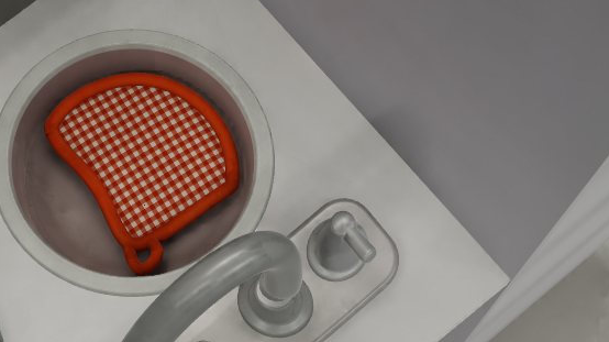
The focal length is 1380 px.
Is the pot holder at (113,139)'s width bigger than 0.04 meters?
Yes

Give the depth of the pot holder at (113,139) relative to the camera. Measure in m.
0.821 meters

